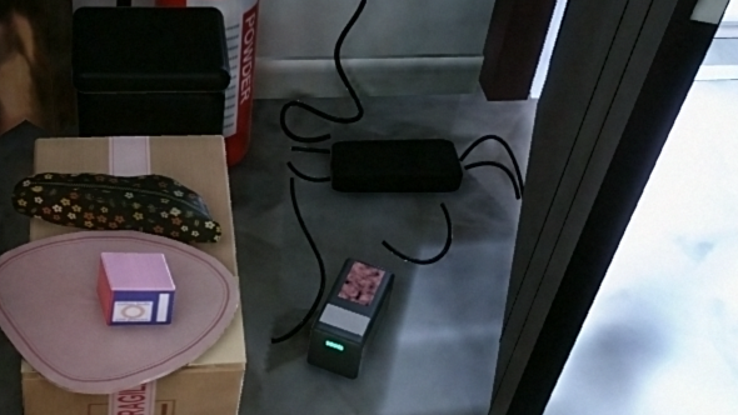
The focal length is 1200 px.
Is the patterned pouch's width under 0.11 metres? Answer yes or no.
Yes
What's the span of the patterned pouch along its longest direction? Answer in a sentence.
Tip to tip, the patterned pouch measures about 0.21 metres.
Give me the range from the camera to the pink tray. Answer in a sentence.
The distance from the camera to the pink tray is 1.24 metres.
Say the depth of the patterned pouch. Answer in a sentence.
In this image, the depth of the patterned pouch is roughly 1.30 metres.
